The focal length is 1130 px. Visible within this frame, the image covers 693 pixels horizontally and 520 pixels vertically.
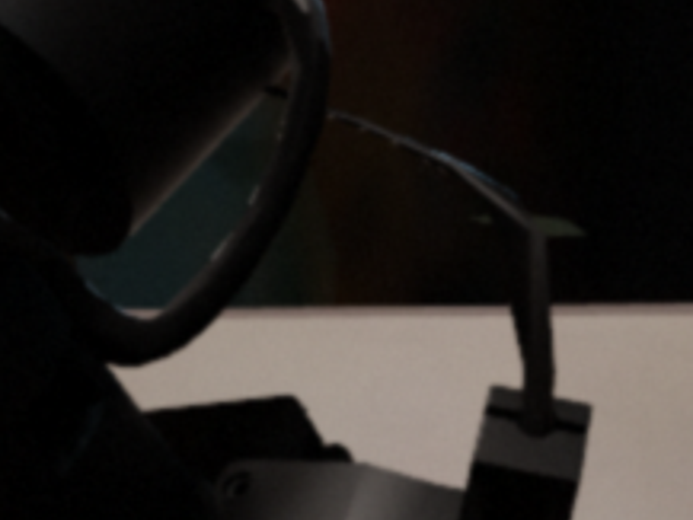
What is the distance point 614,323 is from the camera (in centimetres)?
70.5

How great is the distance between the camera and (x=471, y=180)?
0.21 meters

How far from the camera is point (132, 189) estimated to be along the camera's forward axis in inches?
7.84

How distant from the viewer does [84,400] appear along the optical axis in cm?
19.7

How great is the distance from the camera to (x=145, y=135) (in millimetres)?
198

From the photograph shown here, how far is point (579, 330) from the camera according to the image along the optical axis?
71.3 cm

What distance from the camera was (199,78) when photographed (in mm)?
207

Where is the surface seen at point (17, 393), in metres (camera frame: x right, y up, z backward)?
(-0.050, -0.021, -0.179)

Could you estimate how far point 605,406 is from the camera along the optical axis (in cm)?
69.7

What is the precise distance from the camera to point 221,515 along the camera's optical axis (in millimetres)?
219
